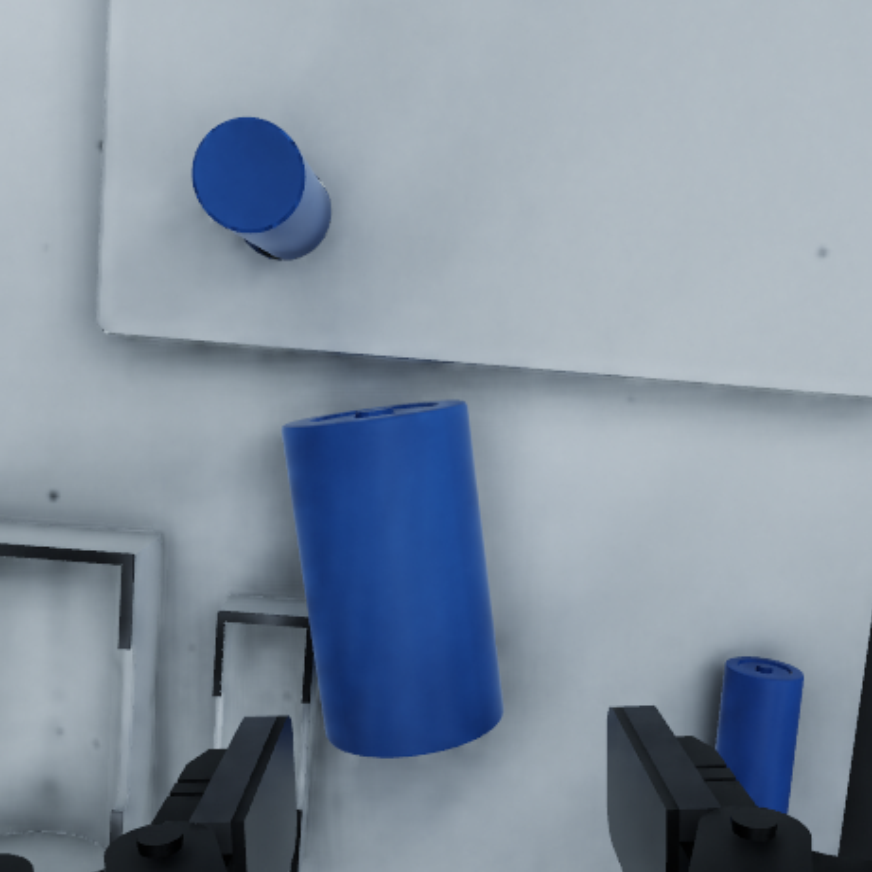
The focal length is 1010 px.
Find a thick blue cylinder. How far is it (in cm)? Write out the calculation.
Pixel: (366, 494)
Opposite edges: (373, 406), (416, 756)
Size in the image = √((416 - 373)² + (756 - 406)²) = 353 px
Actual size ≈ 5.9 cm
Depth = focal length × actual size / size in the image = 1010 × 5.9 / 353 = 16.9 cm
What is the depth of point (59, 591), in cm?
19.9
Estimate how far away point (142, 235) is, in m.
0.178
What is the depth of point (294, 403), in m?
0.196
